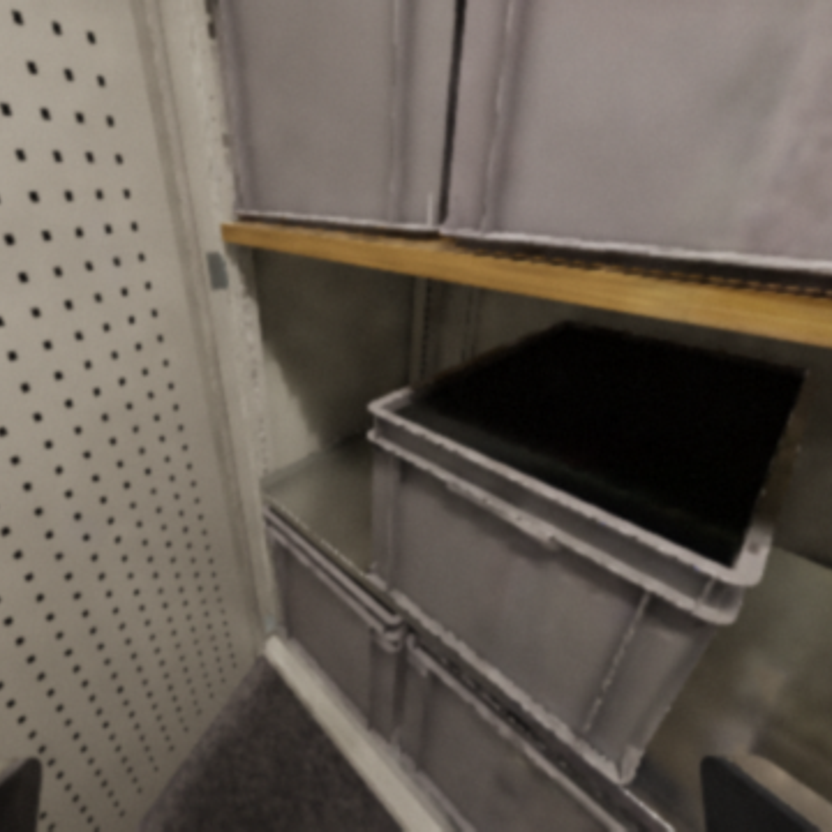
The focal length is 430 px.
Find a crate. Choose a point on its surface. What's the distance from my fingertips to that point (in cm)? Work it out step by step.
Where the fingertips would meet: pixel (370, 763), depth: about 6.9 cm
Crate: pixel (537, 518), depth: about 43.3 cm
Ahead = object depth - fingertip depth = 43.3 - 6.9 = 36.4 cm
Right of the fingertips: about 18.1 cm
Down from the fingertips: about 4.8 cm
Total distance = sqrt(ahead^2 + right^2 + down^2) = sqrt(36.4^2 + 18.1^2 + 4.8^2) = 40.9 cm
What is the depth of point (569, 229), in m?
0.333
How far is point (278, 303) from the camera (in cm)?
84.6
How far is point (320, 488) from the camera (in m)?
0.932
